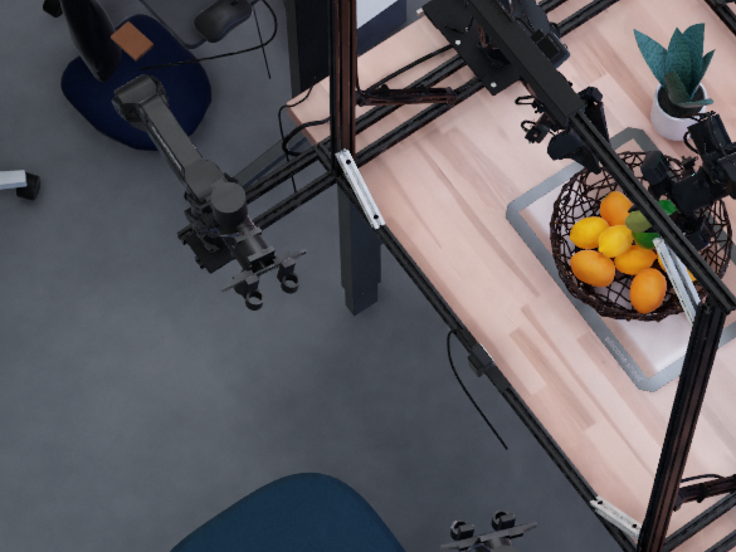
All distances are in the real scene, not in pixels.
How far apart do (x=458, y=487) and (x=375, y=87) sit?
3.184ft

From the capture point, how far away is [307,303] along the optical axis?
5.495 m

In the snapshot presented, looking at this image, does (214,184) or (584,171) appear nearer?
(214,184)

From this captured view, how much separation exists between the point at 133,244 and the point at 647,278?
4.586 ft

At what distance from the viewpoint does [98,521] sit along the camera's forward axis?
5.310m

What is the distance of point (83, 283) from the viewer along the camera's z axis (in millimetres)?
5516

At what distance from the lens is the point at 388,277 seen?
5.517 meters

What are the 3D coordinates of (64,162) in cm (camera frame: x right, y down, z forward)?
(-63.9, -23.9, 562.7)

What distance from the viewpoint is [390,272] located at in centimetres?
552.2

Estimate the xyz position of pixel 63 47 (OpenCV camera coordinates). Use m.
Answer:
(-0.654, -0.492, 5.738)

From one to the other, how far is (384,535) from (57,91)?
1.433 m

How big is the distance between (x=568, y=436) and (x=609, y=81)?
2.237 feet

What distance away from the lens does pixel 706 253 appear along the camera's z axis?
4.582 m

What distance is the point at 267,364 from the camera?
544.2 centimetres

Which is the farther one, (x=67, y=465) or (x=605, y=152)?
(x=67, y=465)

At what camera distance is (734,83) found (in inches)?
187.31
